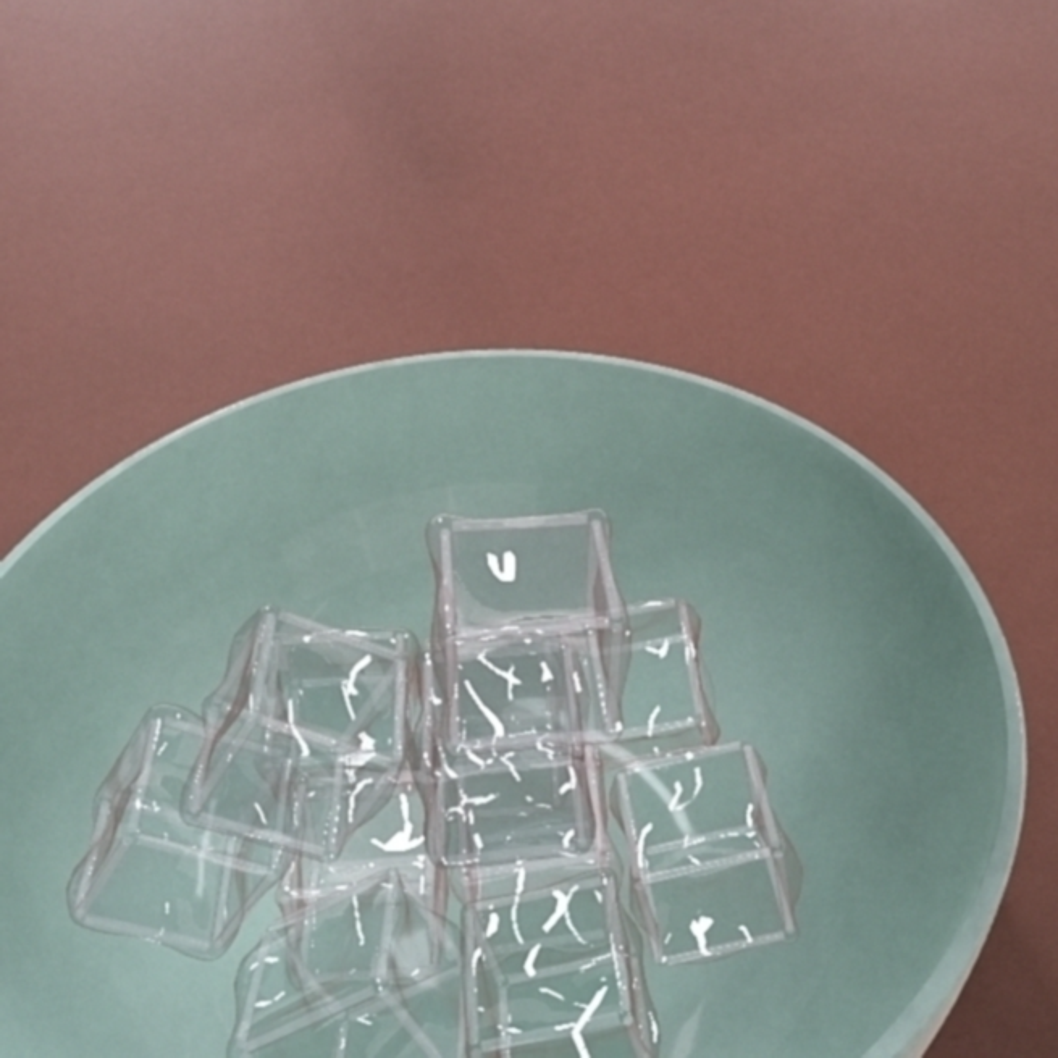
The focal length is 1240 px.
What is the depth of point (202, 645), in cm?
20.0
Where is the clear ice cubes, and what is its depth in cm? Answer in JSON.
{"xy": [554, 659], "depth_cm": 14.3}
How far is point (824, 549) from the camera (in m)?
0.195
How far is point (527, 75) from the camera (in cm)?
46.2
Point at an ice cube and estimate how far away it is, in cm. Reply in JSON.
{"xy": [341, 729], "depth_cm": 15.4}
